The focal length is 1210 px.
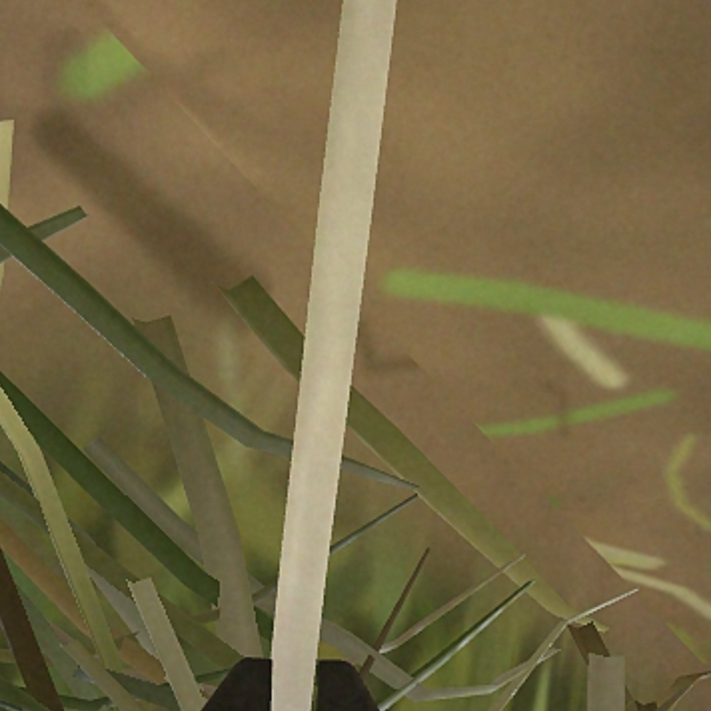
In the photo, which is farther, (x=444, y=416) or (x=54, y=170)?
(x=444, y=416)

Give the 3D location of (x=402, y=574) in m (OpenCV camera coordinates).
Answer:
(0.007, 0.033, 0.182)

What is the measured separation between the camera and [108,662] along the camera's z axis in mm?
155

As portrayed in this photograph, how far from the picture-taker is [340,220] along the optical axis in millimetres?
98

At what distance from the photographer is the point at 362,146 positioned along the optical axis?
0.315 ft

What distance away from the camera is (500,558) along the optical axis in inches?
7.54

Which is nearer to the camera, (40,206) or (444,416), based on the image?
(40,206)

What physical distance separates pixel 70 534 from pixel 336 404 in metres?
0.06

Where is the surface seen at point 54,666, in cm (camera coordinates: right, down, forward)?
(-3.9, 4.1, 15.7)

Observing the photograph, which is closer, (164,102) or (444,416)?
(164,102)

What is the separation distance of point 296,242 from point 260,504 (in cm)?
3.7

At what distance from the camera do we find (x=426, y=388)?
0.18m

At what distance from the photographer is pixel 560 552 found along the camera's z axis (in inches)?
8.31

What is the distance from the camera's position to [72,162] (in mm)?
143

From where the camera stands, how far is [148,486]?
157 millimetres

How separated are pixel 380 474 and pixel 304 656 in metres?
0.06

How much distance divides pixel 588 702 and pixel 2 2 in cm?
14.4
